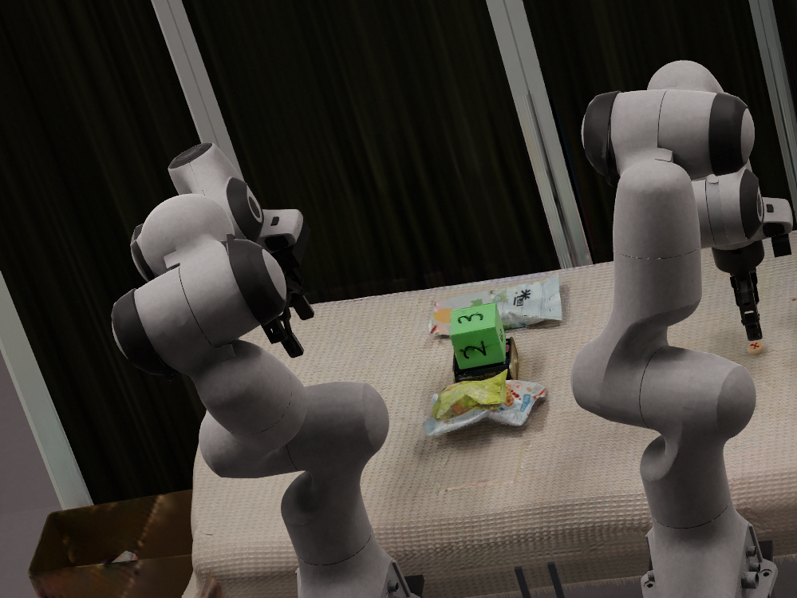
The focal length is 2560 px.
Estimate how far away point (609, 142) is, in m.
3.216
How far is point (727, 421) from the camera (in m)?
3.208
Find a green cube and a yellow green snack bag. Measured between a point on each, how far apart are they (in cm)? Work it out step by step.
Green cube: at (480, 327), depth ≈ 388.5 cm
Yellow green snack bag: at (484, 391), depth ≈ 383.3 cm
Difference in the image plane ≈ 9.7 cm
Depth difference = 388.5 − 383.3 = 5.2 cm
Distance = √(difference in the image plane² + depth difference²) = √(9.7² + 5.2²) = 11.0 cm
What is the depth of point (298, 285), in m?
3.725
